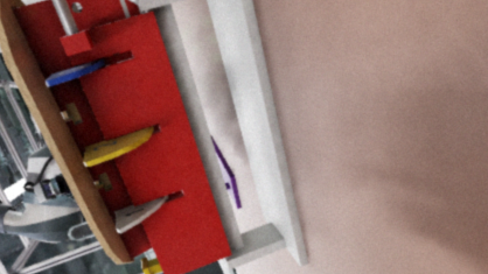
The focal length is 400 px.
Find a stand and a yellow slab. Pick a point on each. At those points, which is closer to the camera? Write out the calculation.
Stand: at (192, 169), depth ≈ 43.6 cm
Yellow slab: at (90, 155), depth ≈ 37.5 cm
Depths: 37.5 < 43.6
Closer: yellow slab
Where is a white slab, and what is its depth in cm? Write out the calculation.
Position in the image: (136, 215)
Edge pixels: (115, 223), (167, 197)
Span in the image = √((167 − 115)² + (223 − 197)²) = 58 px
Actual span ≈ 6.3 cm
Distance from the camera = focal length × actual span ÷ span in the image = 400 × 6.3 ÷ 58 = 43.4 cm
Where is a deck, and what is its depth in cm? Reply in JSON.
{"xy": [13, 37], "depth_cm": 32.5}
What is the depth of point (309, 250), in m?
0.457
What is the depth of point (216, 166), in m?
0.454
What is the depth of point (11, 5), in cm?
34.2
